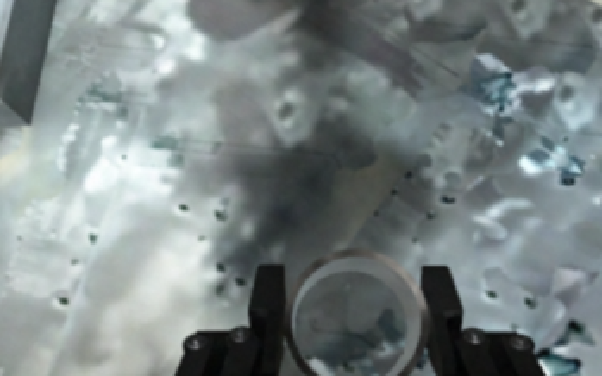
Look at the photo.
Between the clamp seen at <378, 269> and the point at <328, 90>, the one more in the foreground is the clamp seen at <378, 269>.
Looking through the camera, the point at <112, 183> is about 30.9 cm away.
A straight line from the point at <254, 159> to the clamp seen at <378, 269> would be 13.7 cm long.
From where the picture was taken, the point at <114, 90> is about 32.1 cm away.
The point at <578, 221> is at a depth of 30.0 cm.
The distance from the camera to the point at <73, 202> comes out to 30.6 cm.
